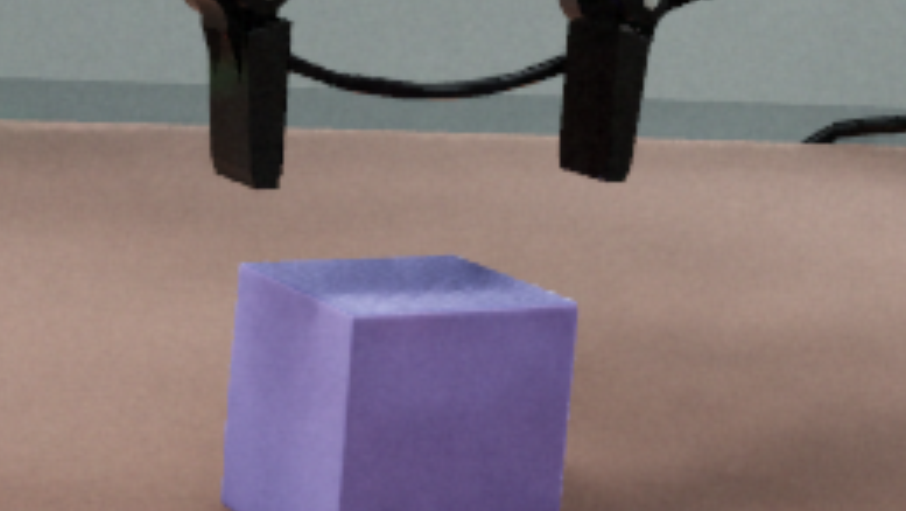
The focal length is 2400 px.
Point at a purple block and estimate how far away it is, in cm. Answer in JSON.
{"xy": [425, 372], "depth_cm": 54.1}
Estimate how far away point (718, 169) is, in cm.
122.9
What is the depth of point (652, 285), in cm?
90.7
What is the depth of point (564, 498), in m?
0.613
